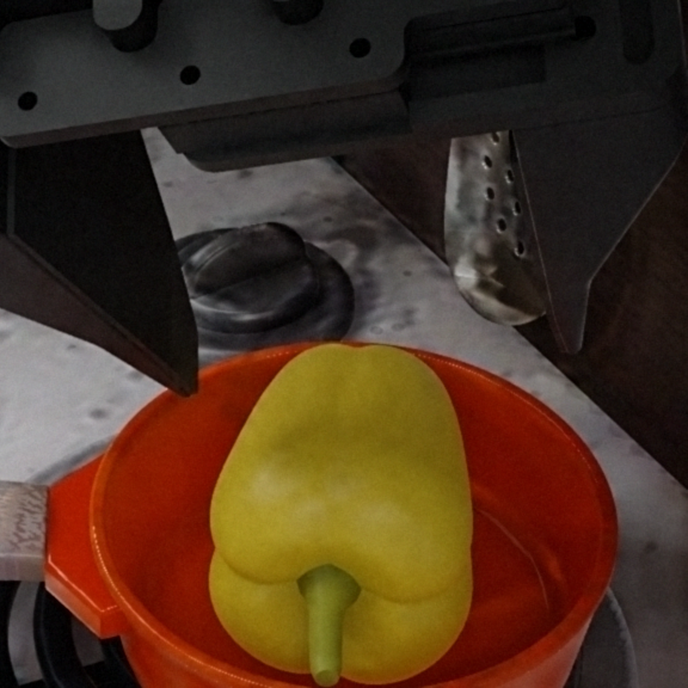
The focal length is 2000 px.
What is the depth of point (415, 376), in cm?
35.2
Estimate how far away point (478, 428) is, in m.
0.375
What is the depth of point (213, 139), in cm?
23.8
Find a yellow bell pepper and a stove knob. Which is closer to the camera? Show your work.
Yellow bell pepper: at (336, 564), depth ≈ 32.8 cm
Stove knob: at (255, 293), depth ≈ 45.3 cm
Comparison: 32.8 < 45.3
Answer: yellow bell pepper
